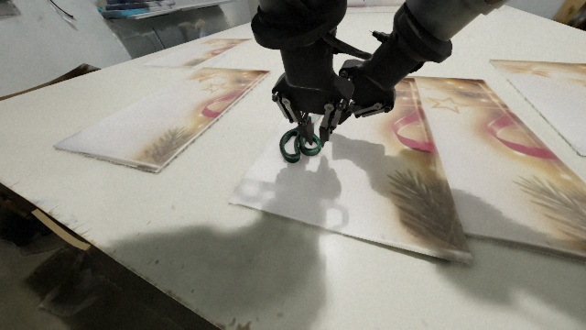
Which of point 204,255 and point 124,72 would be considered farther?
point 124,72

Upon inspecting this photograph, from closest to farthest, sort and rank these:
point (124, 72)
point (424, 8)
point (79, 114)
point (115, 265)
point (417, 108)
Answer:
1. point (424, 8)
2. point (417, 108)
3. point (79, 114)
4. point (124, 72)
5. point (115, 265)

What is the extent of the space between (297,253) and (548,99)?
627mm

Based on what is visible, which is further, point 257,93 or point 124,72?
point 124,72

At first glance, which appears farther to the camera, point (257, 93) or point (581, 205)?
point (257, 93)

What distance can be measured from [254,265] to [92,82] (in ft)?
2.981

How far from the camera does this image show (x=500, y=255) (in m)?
0.192

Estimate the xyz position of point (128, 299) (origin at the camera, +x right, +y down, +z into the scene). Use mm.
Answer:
(-774, 632, 871)

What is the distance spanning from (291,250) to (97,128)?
1.698 ft

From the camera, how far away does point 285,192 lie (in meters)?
0.262

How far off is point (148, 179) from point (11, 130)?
47.6 cm

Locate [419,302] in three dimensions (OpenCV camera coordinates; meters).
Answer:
(0.115, 0.125, 0.168)

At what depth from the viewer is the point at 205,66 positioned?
28.46 inches

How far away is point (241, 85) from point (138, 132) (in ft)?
0.939

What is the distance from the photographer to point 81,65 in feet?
3.696

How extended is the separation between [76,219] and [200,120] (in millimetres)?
254

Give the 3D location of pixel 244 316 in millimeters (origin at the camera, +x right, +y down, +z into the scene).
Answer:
(-45, 138, 168)

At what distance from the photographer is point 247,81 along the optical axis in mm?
572

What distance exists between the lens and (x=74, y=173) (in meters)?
0.321

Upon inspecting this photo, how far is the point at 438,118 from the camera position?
370 millimetres

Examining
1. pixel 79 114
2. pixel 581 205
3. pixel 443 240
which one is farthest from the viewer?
pixel 79 114

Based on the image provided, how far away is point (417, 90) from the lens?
1.463 ft

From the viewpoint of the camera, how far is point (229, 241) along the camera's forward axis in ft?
0.718
